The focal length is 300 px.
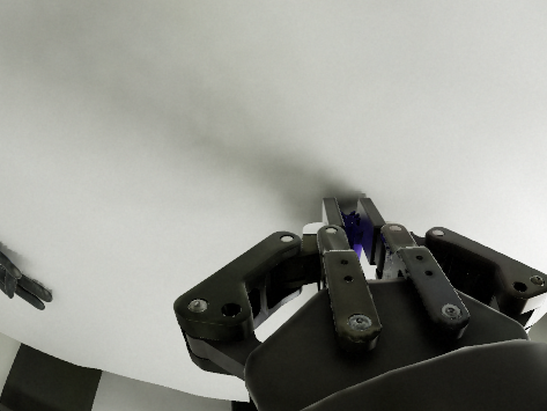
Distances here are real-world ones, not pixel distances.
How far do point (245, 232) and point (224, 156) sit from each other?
5.3 centimetres

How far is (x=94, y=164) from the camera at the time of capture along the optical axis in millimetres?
160

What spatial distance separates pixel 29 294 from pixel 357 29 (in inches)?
15.54

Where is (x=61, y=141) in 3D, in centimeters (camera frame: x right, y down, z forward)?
(-12.8, -3.7, 15.0)

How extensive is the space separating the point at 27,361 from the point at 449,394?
1109 millimetres

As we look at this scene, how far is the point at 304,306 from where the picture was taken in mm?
87

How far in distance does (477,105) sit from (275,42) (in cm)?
10.4

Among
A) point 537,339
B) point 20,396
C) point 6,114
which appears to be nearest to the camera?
point 6,114

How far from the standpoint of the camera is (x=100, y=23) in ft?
0.35

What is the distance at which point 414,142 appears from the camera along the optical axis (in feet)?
0.46

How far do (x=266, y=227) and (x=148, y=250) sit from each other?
0.09 m

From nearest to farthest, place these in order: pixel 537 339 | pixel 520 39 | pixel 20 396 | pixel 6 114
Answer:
pixel 520 39, pixel 6 114, pixel 20 396, pixel 537 339

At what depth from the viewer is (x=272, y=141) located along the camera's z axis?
0.478 ft

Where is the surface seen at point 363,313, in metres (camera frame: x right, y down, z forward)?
(0.023, 0.028, 0.072)

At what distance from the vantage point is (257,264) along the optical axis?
0.338 feet

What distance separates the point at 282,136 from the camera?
0.471 feet

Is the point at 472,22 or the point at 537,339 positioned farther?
the point at 537,339

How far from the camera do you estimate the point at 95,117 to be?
140 millimetres

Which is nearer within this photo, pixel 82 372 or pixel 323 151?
pixel 323 151

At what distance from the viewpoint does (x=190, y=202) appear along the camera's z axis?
0.568 feet

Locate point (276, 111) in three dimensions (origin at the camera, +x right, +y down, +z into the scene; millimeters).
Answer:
(1, -43, 136)

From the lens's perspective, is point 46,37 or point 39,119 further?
point 39,119

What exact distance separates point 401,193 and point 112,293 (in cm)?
25.6
